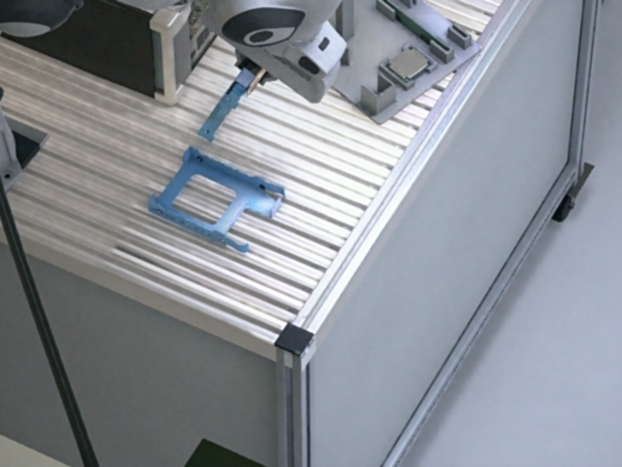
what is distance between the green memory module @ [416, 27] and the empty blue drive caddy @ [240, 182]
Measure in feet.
1.2

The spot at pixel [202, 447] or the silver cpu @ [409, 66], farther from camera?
silver cpu @ [409, 66]

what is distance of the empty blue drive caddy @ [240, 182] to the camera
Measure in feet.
13.9

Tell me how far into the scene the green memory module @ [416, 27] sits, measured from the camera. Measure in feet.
14.4

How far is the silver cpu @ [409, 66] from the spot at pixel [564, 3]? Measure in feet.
1.5

